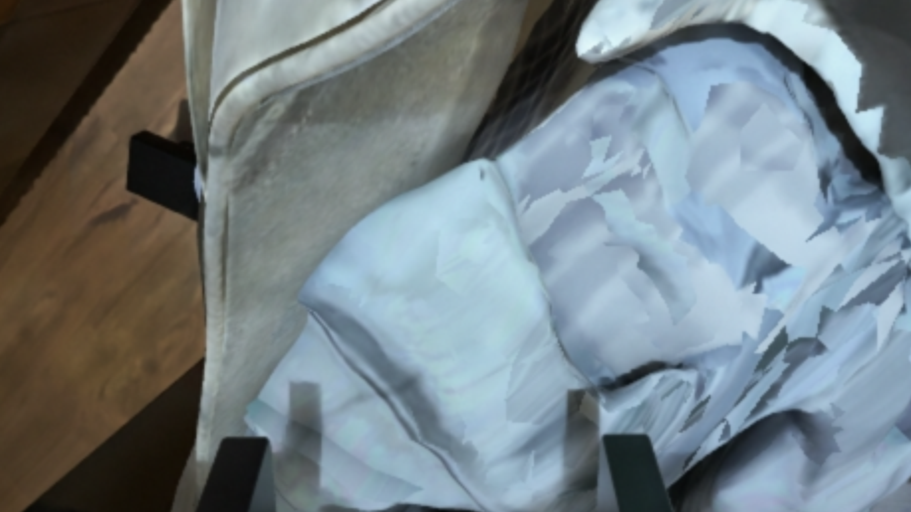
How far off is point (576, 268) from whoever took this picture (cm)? 20.0 cm
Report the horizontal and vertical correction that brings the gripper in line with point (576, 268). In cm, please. 2.9 cm to the right, 0.6 cm up
